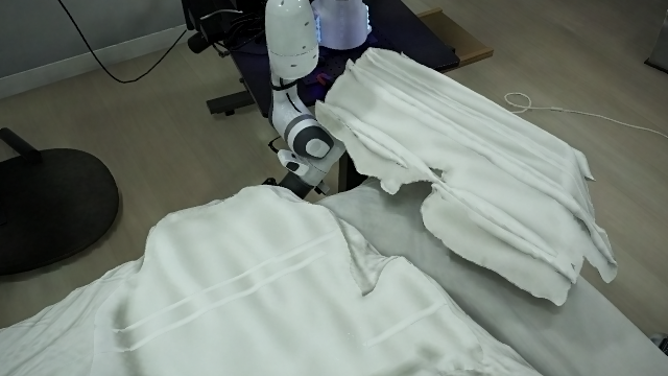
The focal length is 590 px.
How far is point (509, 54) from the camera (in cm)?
302.3
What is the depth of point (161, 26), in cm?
299.1
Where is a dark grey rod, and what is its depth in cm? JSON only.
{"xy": [20, 147], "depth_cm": 235.4}
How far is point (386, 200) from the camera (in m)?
1.435
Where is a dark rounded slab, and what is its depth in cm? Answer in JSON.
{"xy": [69, 196], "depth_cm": 221.9}
